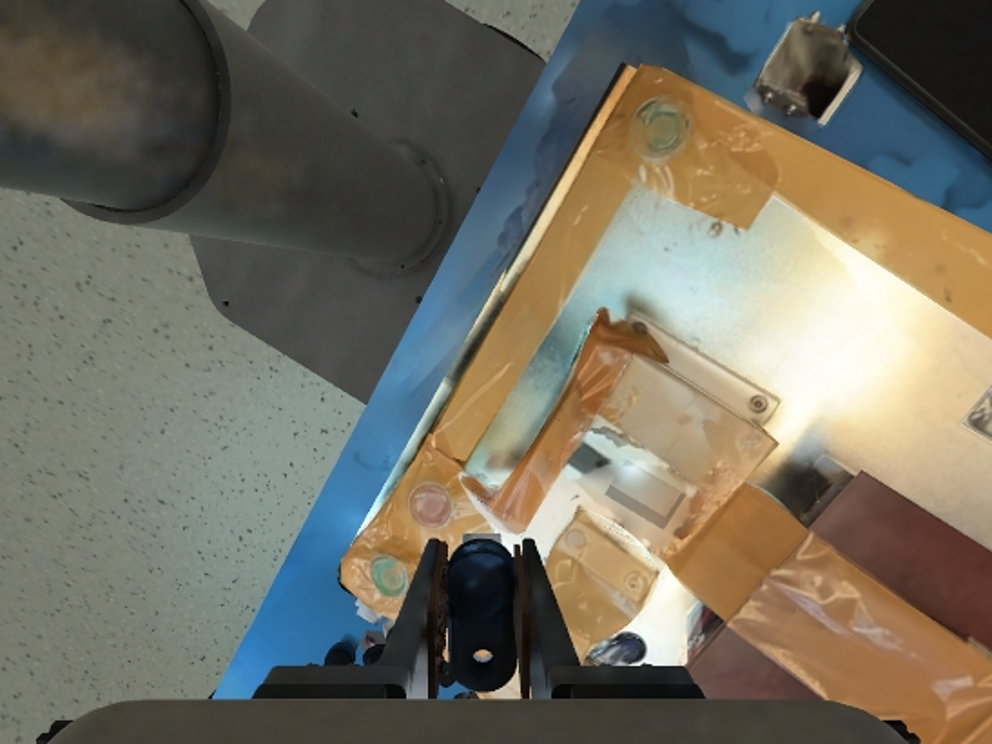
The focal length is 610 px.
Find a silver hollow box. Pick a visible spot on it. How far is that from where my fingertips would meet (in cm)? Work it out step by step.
Where the fingertips would meet: at (481, 577), depth ≈ 19.9 cm
Silver hollow box: at (815, 58), depth ≈ 37.6 cm
Ahead = object depth − fingertip depth = 37.6 − 19.9 = 17.7 cm
Right of the fingertips ≈ 20.6 cm
Down from the fingertips ≈ -27.7 cm
Straight-line distance = √(ahead² + right² + down²) = √(17.7² + 20.6² + (-27.7)²) = 38.8 cm
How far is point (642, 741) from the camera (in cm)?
9.0
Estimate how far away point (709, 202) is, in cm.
28.7
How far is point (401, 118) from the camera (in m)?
0.900
